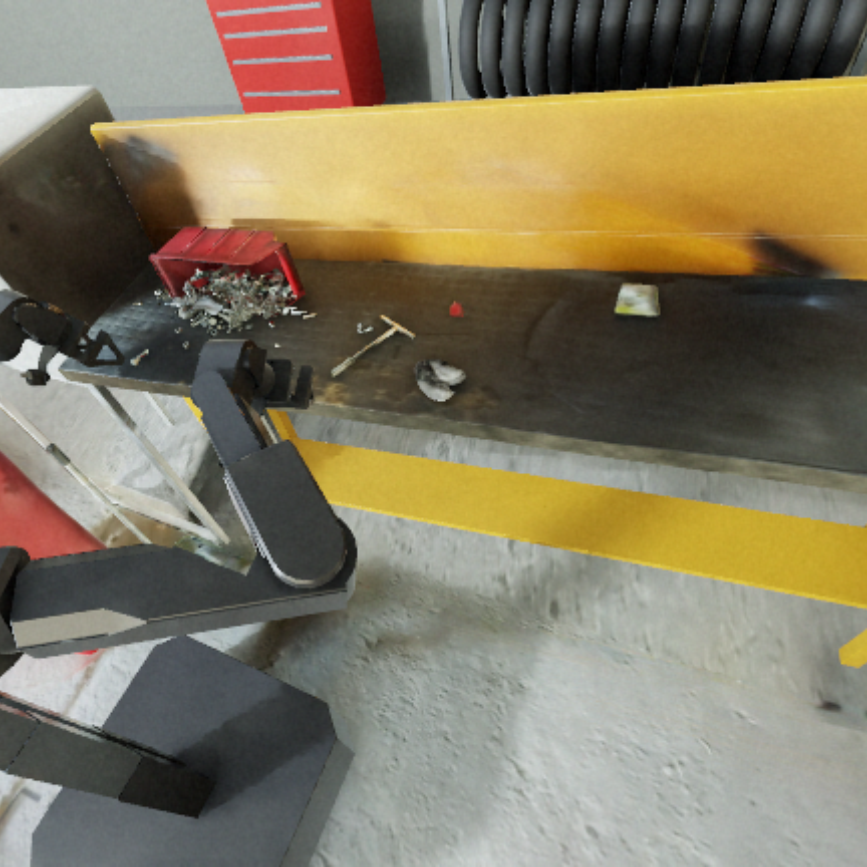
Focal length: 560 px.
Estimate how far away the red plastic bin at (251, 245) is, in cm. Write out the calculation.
Real size ≈ 32.1 cm
Opposite edges: (150, 259), (296, 269)
Size in the image = √((296 − 150)² + (269 − 259)²) = 146 px
Depth = focal length × real size / size in the image = 560 × 32.1 / 146 = 123.1 cm
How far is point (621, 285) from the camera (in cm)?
106.6
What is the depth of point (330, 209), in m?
1.207
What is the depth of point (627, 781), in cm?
141.6
